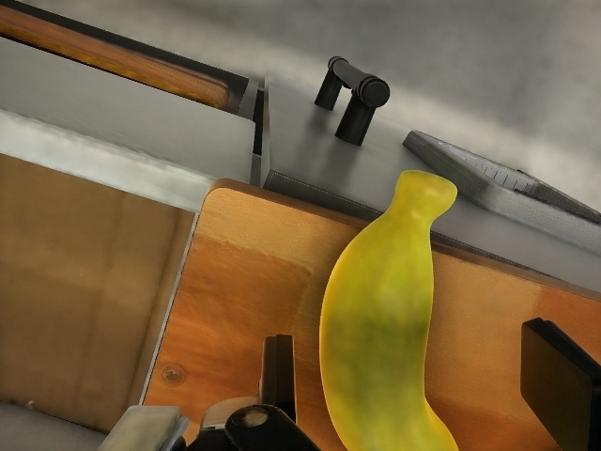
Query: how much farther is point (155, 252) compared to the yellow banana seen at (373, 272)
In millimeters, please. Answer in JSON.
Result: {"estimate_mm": 109}
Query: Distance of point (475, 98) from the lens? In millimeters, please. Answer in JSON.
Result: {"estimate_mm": 745}
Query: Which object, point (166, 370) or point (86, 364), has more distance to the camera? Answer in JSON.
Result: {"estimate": "point (86, 364)"}
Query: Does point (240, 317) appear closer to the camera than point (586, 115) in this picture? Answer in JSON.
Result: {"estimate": true}
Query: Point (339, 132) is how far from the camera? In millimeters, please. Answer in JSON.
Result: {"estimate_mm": 344}
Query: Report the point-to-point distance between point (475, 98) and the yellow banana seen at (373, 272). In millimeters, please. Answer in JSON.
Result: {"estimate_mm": 631}
